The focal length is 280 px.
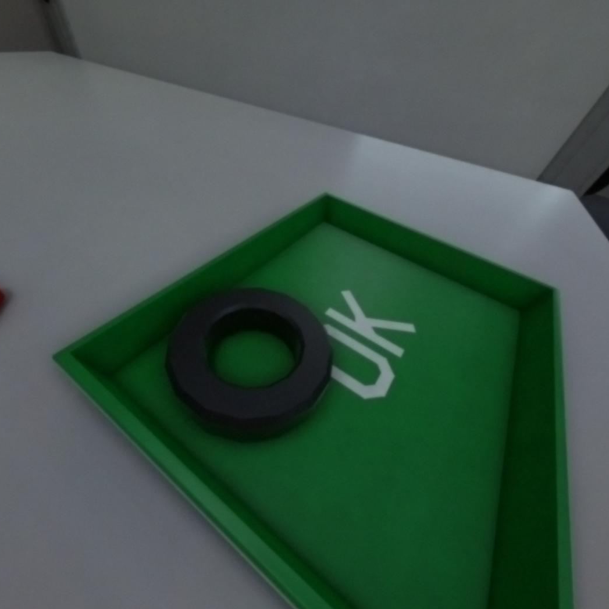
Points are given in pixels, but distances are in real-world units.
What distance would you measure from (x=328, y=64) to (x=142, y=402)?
32.0 centimetres

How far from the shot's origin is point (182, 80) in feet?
1.043

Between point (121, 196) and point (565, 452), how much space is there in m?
0.188

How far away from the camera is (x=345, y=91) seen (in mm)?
270

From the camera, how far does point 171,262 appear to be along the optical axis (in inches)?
4.27

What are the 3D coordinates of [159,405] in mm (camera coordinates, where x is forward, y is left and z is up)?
(66, 36, -25)

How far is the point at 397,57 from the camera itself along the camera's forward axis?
0.243 metres

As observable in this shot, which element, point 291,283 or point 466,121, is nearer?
point 291,283

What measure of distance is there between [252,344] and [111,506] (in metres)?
0.048

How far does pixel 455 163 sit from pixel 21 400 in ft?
1.052

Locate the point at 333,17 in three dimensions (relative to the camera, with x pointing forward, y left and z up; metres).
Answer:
(0.241, -0.021, 0.243)

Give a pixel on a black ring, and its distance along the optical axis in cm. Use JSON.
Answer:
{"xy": [196, 377], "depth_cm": 6.0}

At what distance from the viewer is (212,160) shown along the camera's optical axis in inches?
7.25

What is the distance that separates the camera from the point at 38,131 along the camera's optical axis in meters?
0.174

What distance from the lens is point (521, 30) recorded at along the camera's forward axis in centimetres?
21.2

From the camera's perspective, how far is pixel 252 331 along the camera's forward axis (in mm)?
87

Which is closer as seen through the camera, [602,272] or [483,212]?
[602,272]

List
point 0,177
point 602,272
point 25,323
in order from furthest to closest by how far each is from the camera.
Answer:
1. point 602,272
2. point 0,177
3. point 25,323
